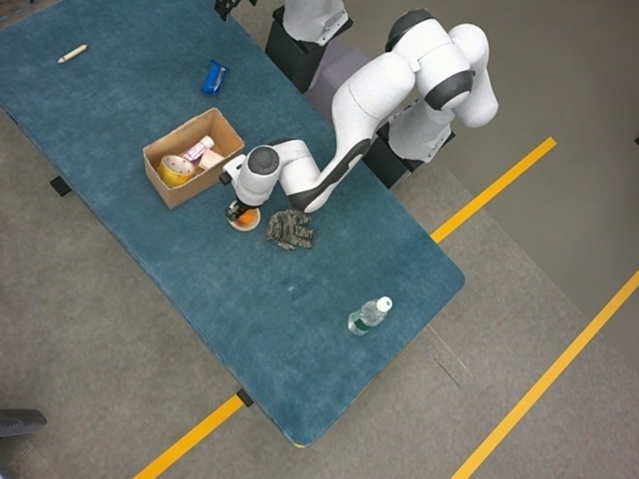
Between point (568, 317) and the blue snack packet near (215, 80), the lens is nearest to the blue snack packet near (215, 80).
The camera is separated from the striped glove near (281, 226) by 1.61m.
In terms of distance to the camera, between the clear water bottle near (359, 320) and point (521, 445) the larger belongs to point (521, 445).
